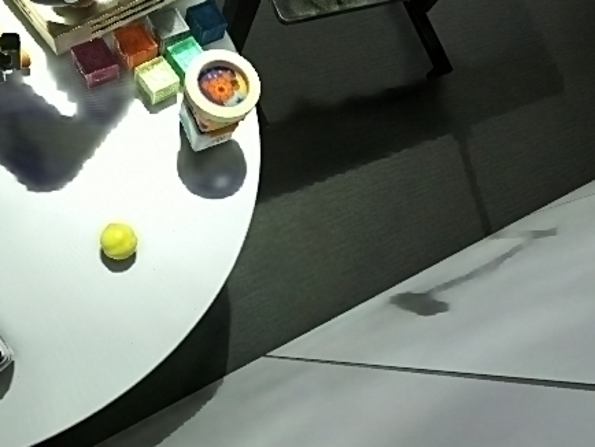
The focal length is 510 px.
Question: How far is the pink building block at [93, 70] from the orange building block at [136, 45]?
Answer: 0.084m.

Question: How far is the spot at [479, 174] from me, looking through this camera?
Answer: 2.012m.

Question: Range to the spot at [581, 243]?
Answer: 1.037m.

Question: Tell me the distance between the camera and the orange building block at [136, 45].
Answer: 0.873m.

Question: Is the blue building block at [202, 29] nearer than 0.6m to the camera or not? Write 1 for yes and 0 for no.
Answer: 0

Question: How far back from the pink building block at [93, 70] is the spot at [206, 355] along the optical axis?
Answer: 0.717m.

